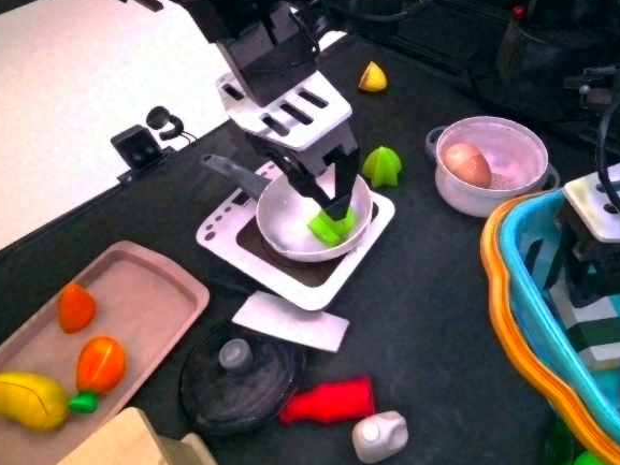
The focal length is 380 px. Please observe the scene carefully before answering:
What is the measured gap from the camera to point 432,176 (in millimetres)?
457

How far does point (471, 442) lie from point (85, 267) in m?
0.43

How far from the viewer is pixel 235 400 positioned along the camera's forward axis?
314 mm

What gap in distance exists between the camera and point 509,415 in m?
0.30

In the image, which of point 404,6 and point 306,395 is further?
point 404,6

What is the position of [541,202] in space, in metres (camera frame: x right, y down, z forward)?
(0.167, -0.022, 0.259)

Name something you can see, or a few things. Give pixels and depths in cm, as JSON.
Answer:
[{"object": "yellow banana", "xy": [10, 400], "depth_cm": 33.7}, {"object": "black toy pot lid", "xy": [229, 382], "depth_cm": 32.5}, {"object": "toy cleaver", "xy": [260, 308], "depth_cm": 37.1}]

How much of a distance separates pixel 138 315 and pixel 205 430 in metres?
0.15

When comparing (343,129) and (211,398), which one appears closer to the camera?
(343,129)

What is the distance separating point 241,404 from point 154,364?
10.0cm

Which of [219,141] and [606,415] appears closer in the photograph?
[606,415]

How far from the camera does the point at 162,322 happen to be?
0.40m

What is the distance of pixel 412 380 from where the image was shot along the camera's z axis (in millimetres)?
326

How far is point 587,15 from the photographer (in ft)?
1.38

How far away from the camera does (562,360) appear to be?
20.0cm

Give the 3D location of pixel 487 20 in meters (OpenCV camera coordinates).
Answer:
(0.314, -0.374, 0.641)

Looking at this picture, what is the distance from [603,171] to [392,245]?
24.1 cm

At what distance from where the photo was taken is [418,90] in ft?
1.83
